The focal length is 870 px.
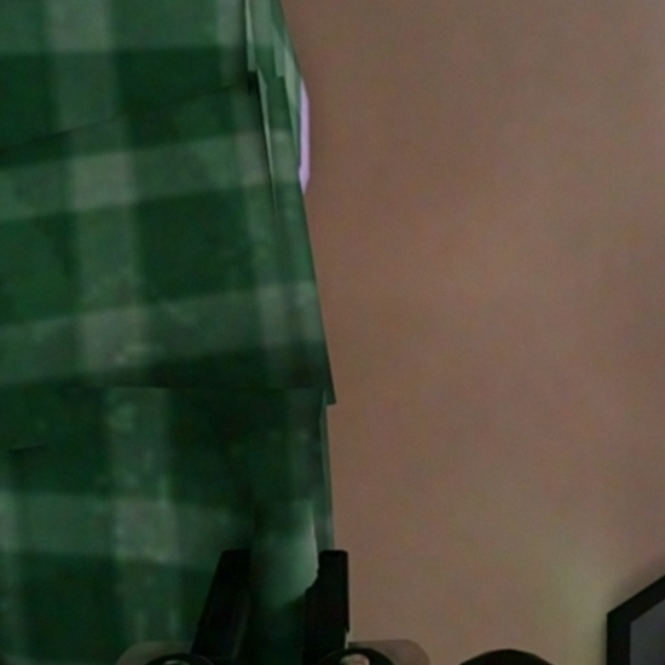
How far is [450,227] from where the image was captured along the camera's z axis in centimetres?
35.0

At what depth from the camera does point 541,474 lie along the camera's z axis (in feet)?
1.35

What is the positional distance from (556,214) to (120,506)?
0.27 m

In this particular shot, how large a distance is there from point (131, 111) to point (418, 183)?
148 mm

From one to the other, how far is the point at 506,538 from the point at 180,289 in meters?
0.25

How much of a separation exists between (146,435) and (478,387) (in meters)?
0.21

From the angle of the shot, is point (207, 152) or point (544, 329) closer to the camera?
point (207, 152)

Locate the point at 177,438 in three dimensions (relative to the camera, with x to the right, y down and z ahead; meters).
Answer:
(-0.032, 0.022, 0.181)

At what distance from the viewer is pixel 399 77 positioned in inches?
12.68

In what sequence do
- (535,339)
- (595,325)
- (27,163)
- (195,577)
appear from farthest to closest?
(595,325) → (535,339) → (27,163) → (195,577)

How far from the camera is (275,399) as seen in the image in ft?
0.58

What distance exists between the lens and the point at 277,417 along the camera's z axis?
174 mm

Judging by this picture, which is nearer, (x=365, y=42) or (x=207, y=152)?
(x=207, y=152)

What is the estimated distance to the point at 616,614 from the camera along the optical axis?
46.2 centimetres

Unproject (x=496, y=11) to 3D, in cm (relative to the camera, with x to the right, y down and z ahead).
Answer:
(6.7, -13.0, 35.3)

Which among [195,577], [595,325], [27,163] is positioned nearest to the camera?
[195,577]

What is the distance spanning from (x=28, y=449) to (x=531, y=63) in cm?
27.4

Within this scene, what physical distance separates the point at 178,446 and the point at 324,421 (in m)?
0.03

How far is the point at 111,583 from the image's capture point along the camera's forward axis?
193 mm

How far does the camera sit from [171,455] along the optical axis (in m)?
0.18

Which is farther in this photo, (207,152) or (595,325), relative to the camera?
(595,325)

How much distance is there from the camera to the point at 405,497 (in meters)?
0.35

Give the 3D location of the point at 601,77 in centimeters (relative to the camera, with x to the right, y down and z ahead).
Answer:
(12.6, -11.9, 40.7)
